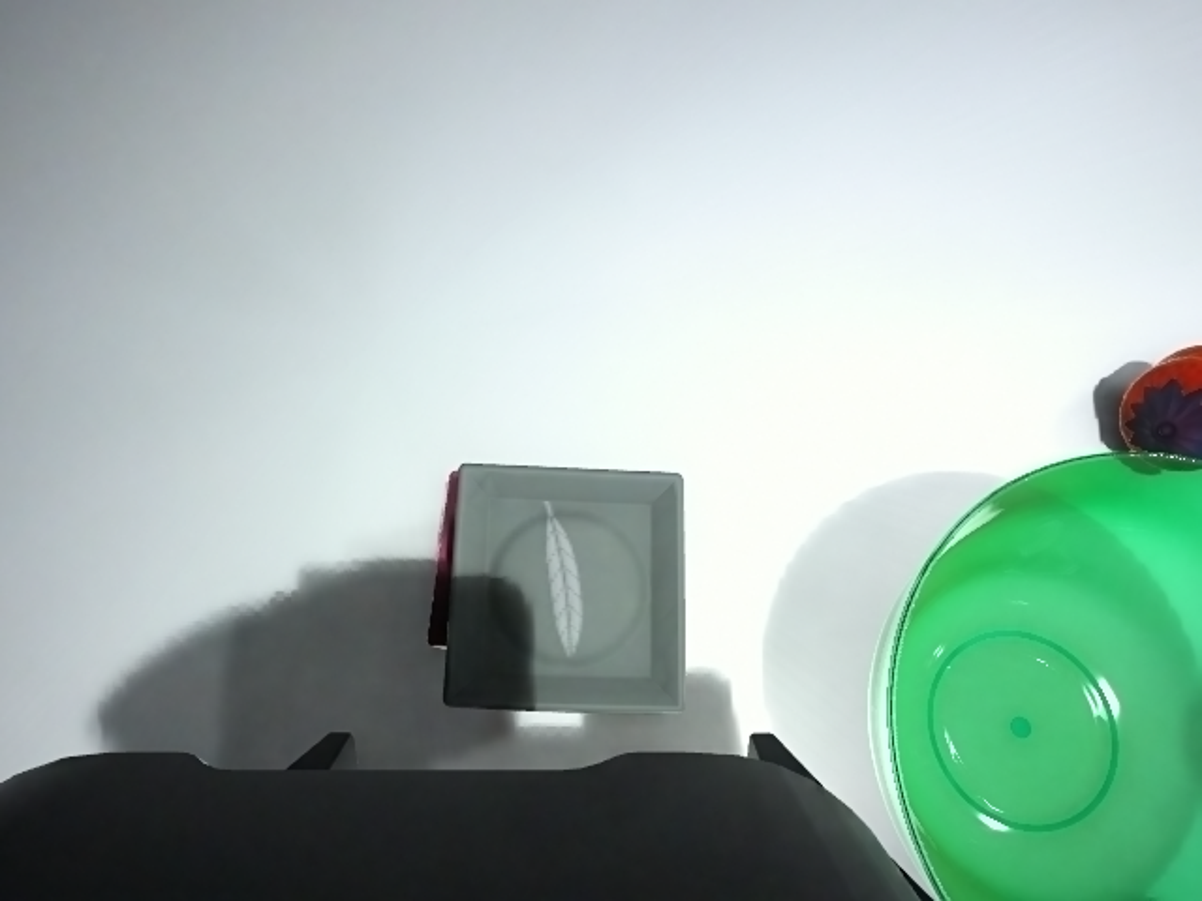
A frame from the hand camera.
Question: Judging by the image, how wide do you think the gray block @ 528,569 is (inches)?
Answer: approximately 2.1 in

